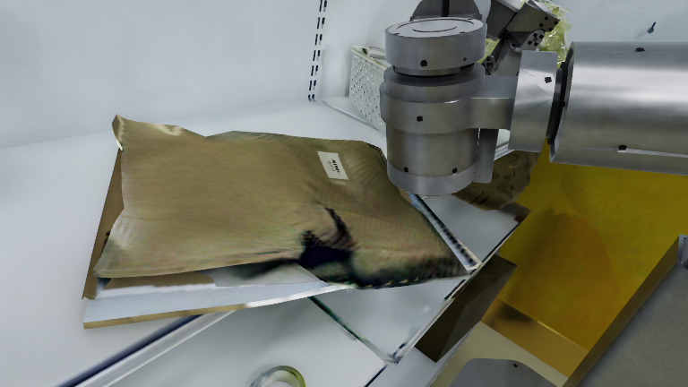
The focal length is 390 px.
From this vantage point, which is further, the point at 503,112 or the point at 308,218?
the point at 308,218

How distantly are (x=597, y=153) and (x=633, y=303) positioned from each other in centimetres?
65.0

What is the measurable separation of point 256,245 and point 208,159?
14.3 cm

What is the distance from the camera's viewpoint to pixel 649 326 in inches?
24.58

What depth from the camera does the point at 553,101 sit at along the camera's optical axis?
22.2 centimetres

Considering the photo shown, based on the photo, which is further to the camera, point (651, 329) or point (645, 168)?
point (651, 329)

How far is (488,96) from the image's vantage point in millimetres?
234

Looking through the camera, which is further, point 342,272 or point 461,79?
point 342,272

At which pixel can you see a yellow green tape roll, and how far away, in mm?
(284, 374), 661 mm

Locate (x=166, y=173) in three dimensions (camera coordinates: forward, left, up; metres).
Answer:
(0.346, 0.159, 0.018)

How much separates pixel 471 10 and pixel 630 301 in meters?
0.728

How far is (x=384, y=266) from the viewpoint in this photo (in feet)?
0.965

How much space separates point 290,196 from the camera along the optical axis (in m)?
0.339

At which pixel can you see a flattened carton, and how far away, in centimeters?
(176, 292), 25.5 centimeters

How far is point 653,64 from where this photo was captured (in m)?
0.194

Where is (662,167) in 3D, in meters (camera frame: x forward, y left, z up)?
(0.209, -0.173, 0.014)

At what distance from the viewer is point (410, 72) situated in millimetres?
234

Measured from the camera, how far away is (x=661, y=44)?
202 mm

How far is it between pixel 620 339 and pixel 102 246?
78.4cm
